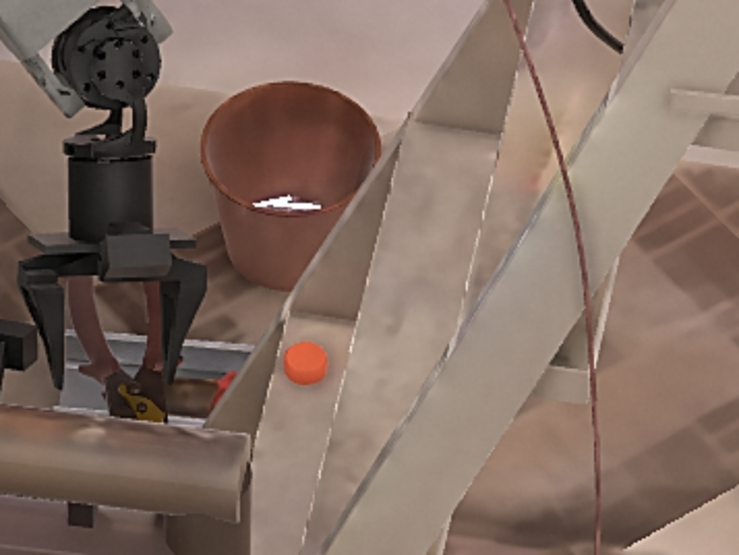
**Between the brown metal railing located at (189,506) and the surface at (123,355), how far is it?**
The brown metal railing located at (189,506) lies at a distance from the surface at (123,355) of about 1.04 meters.

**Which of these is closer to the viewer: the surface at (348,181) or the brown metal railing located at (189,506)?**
Of the brown metal railing located at (189,506) and the surface at (348,181), the one nearer the lens is the brown metal railing located at (189,506).

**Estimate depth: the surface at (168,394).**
The image puts the surface at (168,394) at a depth of 5.19 meters.

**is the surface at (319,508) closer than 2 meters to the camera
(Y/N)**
N

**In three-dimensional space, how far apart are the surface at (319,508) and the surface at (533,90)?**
From the surface at (319,508) to the surface at (533,90) it is 0.29 meters.

